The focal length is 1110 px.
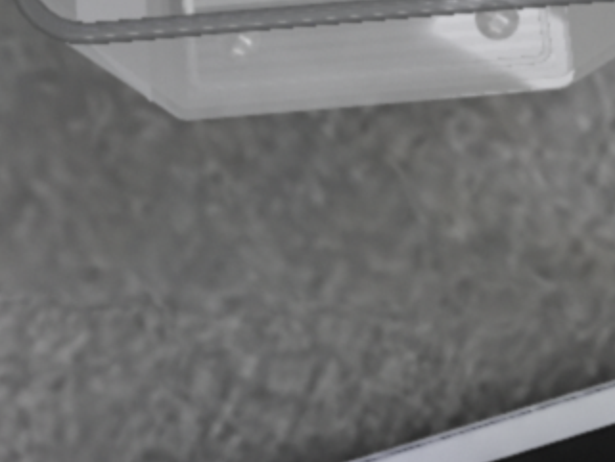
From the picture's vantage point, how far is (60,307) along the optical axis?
0.215 m

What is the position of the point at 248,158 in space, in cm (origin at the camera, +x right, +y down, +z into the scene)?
(-1.2, -1.4, 21.9)

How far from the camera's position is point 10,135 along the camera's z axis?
0.221 metres

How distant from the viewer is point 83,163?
0.220 m

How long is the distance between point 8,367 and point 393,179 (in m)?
0.083

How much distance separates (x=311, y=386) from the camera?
21.2 cm

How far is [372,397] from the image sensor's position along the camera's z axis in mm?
211

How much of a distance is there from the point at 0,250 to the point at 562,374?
0.365 feet

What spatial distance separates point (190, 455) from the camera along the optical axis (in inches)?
8.28

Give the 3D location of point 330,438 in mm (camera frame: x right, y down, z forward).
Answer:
(4, 39, 210)

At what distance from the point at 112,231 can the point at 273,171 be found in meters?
0.034

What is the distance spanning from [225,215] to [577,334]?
2.83 inches

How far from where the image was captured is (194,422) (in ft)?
0.693

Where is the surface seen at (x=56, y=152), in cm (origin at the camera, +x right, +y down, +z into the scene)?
(-5.0, -1.6, 22.1)

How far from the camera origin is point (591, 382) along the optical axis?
0.692 feet

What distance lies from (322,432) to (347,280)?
1.15 inches

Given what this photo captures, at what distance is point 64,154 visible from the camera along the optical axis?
22.0 centimetres

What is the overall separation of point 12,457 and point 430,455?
3.09 inches
